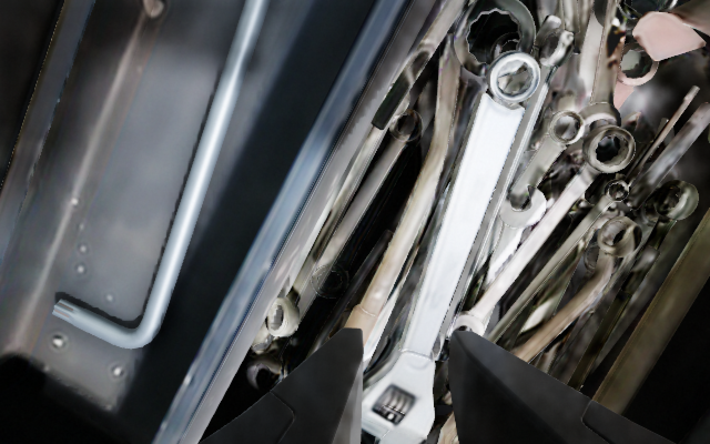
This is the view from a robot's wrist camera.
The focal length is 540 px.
**Question:** Let me know the depth of the silver adjustable wrench at (472, 188). I need it in inches.
**Answer:** approx. 10.2 in

**Question:** Now find how far the silver adjustable wrench at (472, 188) is from the thin spanner at (533, 288). I need it in inches.
**Answer:** approx. 2.8 in

**Question:** I'd like the distance from the camera to the thin spanner at (533, 288). I need it in inches.
**Answer:** approx. 11.3 in

**Question:** What's the straight distance from the spot at (150, 242) over to the small combination spanner at (514, 264) (inches)?
**Answer:** approx. 7.1 in

**Question:** I'd like the distance from the camera to the small combination spanner at (514, 264). I need it in inches.
**Answer:** approx. 11.1 in

**Question:** Figure out whether the spot at (225, 385) or the spot at (587, 386) is nearer the camera.
**Answer:** the spot at (225, 385)

**Question:** distance from camera to the spot at (154, 182) (inches)?
**Answer:** approx. 8.9 in

